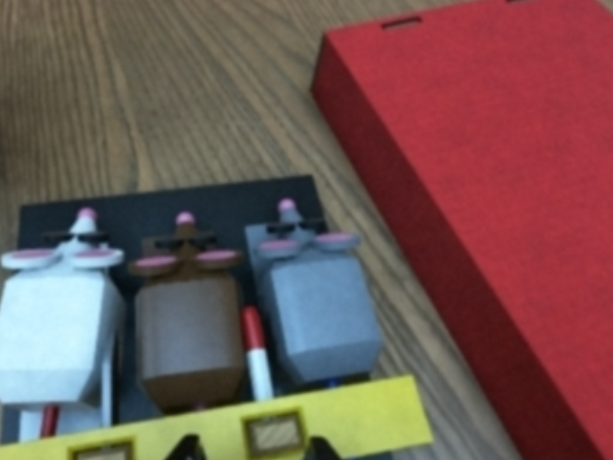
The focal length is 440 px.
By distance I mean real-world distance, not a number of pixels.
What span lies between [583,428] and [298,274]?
107mm

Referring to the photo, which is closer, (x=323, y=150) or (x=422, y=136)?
(x=422, y=136)

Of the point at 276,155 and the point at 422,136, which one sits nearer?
the point at 422,136

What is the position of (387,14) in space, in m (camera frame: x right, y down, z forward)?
(0.052, -0.151, 0.325)

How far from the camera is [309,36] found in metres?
0.302

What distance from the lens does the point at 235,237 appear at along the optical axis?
0.212 m

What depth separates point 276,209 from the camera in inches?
8.81

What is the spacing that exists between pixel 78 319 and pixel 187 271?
0.135 feet

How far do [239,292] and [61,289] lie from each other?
0.063 meters

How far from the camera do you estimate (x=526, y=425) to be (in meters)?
0.182

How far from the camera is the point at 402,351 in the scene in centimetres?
20.4

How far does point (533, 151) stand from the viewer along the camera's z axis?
0.217 metres

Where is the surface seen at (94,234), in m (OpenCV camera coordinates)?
(-0.088, 0.002, 0.171)

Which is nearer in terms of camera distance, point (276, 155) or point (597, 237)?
point (597, 237)

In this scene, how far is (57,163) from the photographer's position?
221mm

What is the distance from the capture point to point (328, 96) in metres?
0.254

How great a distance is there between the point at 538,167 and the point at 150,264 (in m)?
0.174
